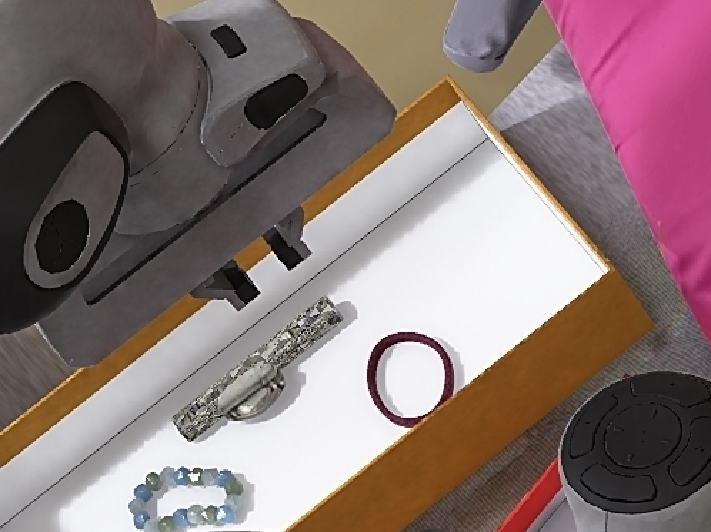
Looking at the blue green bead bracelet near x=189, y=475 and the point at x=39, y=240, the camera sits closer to the point at x=39, y=240.
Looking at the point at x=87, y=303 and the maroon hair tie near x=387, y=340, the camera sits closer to the point at x=87, y=303.
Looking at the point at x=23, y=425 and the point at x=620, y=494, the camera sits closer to the point at x=620, y=494.
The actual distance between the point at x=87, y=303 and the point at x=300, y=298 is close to 0.3 m.
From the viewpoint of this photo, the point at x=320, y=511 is 1.4 m away.
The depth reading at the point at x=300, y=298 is 1.6 m.
